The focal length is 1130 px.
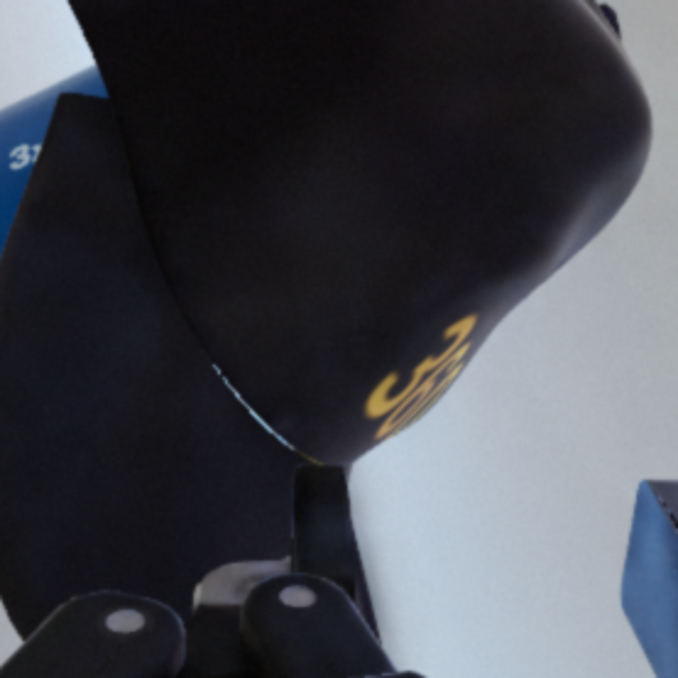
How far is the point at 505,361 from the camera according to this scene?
21.60 inches

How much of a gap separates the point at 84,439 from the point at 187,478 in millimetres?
23

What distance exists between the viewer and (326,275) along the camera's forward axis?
207 mm

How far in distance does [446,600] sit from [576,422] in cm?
10.7

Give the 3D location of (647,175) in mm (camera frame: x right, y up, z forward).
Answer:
(142, 74, 534)

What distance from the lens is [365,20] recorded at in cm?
21.0

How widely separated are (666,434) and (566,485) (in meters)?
0.05

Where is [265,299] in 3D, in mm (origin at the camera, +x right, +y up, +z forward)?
(-13, 7, 205)

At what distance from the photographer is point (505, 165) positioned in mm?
209

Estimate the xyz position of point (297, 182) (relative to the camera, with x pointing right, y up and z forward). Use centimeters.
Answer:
(-0.7, 2.7, 20.3)

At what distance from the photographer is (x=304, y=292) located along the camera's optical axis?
20.7cm

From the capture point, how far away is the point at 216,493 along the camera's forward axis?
0.20 metres

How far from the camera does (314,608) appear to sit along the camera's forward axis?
11.8 cm

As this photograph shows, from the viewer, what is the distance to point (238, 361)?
20.7 cm

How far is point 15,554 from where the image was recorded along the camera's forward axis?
17.2 centimetres
